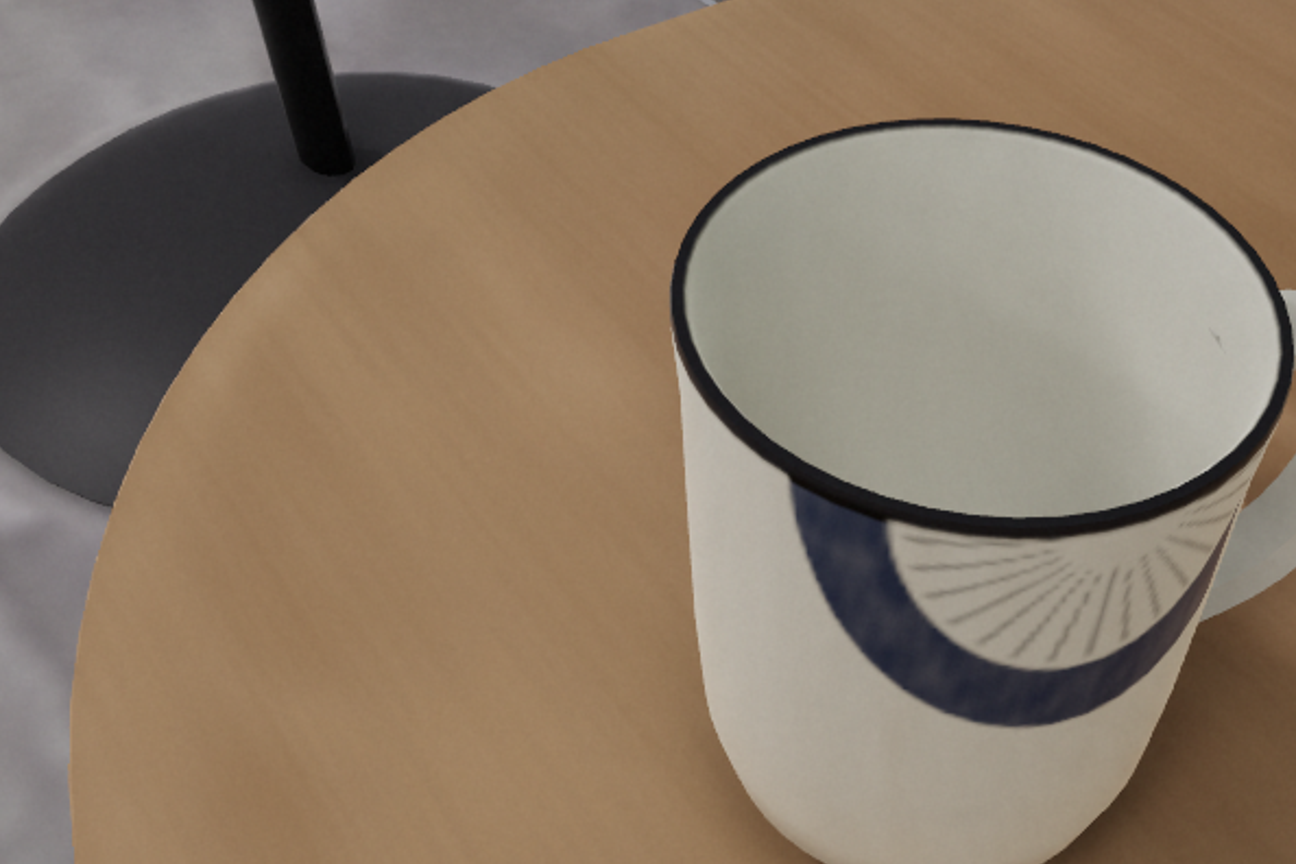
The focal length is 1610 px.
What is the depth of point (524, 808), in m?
0.258
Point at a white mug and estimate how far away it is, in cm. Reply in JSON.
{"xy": [941, 402], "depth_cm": 27.0}
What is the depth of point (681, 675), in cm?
27.9
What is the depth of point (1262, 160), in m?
0.403
